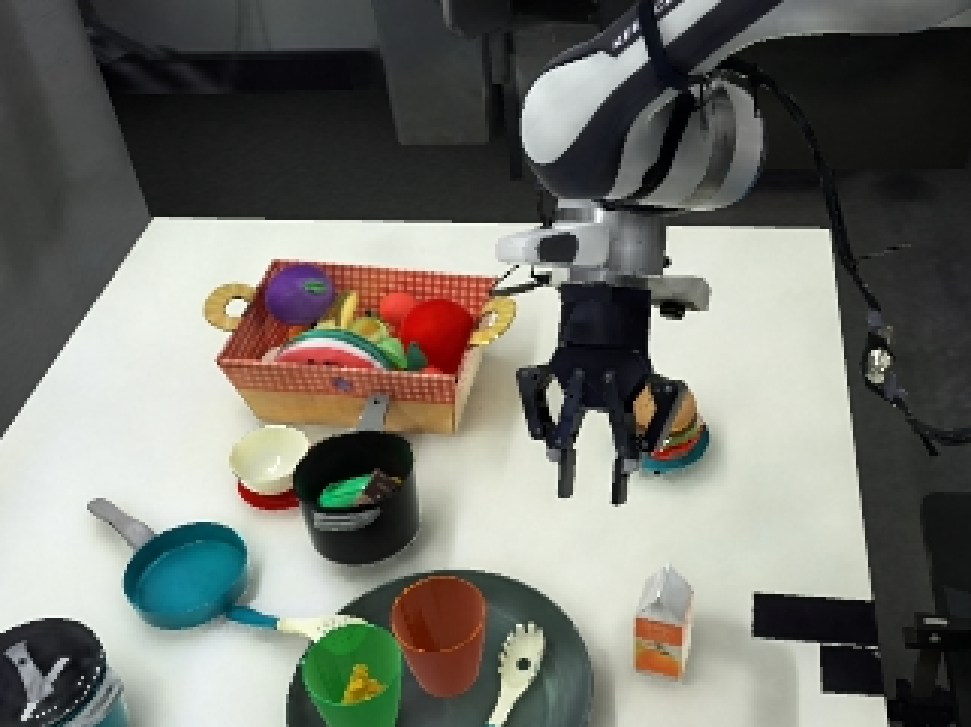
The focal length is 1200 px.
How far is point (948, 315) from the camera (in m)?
2.653
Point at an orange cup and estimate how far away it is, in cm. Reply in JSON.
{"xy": [423, 625], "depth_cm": 102.6}
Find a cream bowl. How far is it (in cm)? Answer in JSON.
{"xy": [266, 463], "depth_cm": 124.0}
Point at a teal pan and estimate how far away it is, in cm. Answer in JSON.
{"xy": [203, 583], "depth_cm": 112.6}
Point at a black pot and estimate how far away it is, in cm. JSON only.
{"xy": [360, 453], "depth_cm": 117.8}
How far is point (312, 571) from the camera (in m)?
1.134
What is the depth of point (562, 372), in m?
0.956
